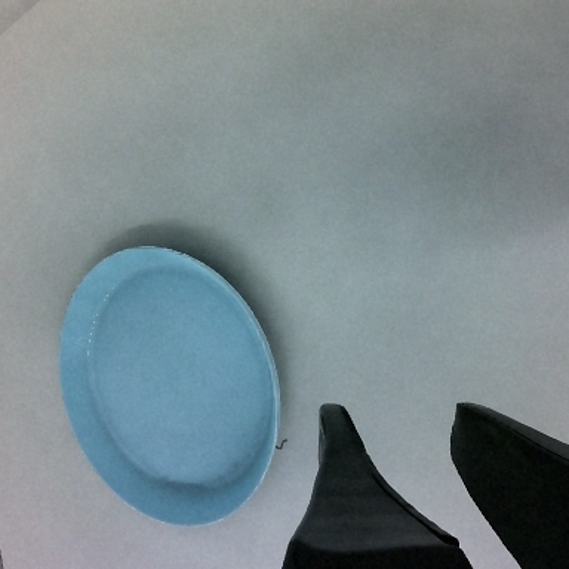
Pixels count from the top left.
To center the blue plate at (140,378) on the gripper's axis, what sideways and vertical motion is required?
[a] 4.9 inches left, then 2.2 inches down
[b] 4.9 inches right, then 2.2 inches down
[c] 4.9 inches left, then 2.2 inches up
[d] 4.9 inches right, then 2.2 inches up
a
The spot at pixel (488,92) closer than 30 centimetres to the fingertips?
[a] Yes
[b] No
a
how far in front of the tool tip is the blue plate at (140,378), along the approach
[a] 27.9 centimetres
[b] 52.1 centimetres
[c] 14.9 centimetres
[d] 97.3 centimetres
c
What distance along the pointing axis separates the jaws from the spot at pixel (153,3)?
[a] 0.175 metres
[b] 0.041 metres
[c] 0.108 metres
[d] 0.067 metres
a
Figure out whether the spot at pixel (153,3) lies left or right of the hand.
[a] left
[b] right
a
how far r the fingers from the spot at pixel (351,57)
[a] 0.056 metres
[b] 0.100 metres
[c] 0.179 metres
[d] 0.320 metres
c
